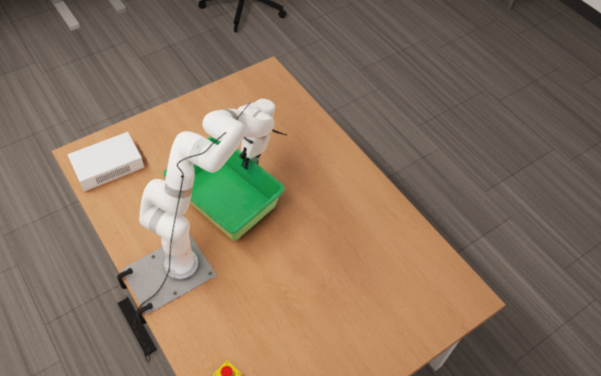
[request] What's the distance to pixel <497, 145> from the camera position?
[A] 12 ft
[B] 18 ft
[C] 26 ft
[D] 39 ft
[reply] [A] 12 ft
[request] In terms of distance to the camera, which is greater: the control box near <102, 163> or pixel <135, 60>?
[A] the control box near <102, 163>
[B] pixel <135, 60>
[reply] [B] pixel <135, 60>
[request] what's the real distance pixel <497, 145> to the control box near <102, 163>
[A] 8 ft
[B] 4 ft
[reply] [A] 8 ft
